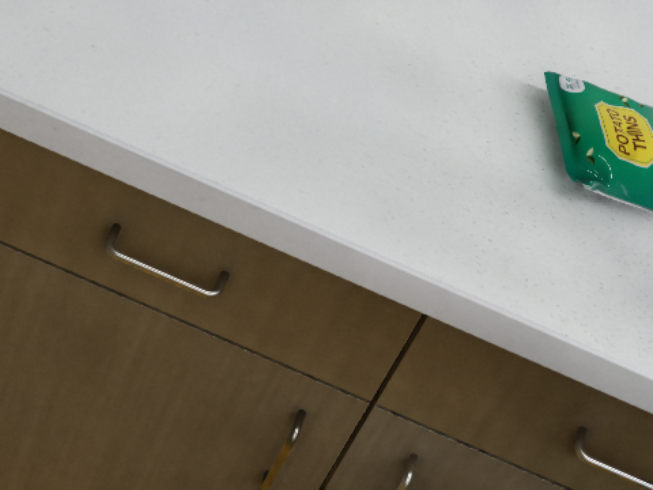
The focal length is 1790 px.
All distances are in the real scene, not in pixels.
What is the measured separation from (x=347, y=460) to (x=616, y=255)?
323 mm

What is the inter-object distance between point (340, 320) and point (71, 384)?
0.299 m

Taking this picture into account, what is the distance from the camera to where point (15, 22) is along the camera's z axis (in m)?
1.461

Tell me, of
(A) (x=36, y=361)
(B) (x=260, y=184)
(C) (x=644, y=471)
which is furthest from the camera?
(A) (x=36, y=361)

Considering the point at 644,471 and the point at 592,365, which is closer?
the point at 592,365

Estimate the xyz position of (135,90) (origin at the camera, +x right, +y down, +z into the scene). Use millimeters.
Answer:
(-156, -126, 1456)

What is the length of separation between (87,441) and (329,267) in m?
0.405

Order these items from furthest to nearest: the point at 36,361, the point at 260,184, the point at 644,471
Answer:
1. the point at 36,361
2. the point at 644,471
3. the point at 260,184

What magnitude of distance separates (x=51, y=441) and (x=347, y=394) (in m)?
0.331

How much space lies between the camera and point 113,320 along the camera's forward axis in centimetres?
159.9

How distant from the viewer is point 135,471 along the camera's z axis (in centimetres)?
173.9

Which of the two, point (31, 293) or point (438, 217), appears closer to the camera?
point (438, 217)

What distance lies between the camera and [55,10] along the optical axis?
1487mm

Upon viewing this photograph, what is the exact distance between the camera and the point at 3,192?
1.524m

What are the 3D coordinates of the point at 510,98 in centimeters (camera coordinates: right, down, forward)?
(16.6, -13.1, 161.0)

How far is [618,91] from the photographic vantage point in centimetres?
166.9

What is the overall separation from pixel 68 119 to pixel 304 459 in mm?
433

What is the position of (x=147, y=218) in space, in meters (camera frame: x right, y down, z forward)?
(-0.151, -0.022, 1.502)

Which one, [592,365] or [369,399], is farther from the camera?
[369,399]

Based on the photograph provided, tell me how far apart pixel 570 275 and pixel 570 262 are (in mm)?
16

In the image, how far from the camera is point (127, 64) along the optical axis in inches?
57.98

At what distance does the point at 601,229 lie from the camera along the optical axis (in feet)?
5.036

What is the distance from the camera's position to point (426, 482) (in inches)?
64.64
